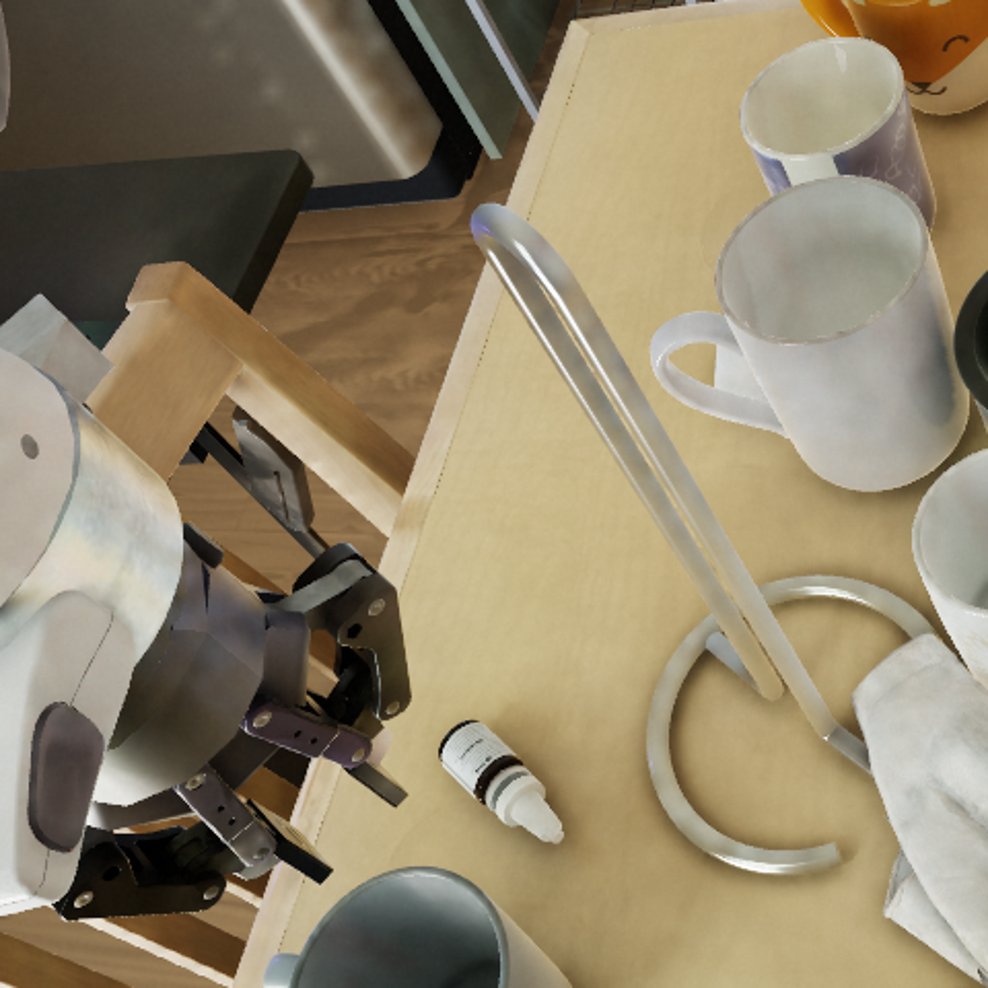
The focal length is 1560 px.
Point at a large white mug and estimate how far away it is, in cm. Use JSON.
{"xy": [879, 318], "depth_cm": 60.4}
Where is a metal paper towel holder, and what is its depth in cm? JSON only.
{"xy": [507, 231], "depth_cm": 41.3}
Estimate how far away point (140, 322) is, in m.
0.799
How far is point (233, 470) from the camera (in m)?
0.964
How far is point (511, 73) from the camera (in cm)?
208.1
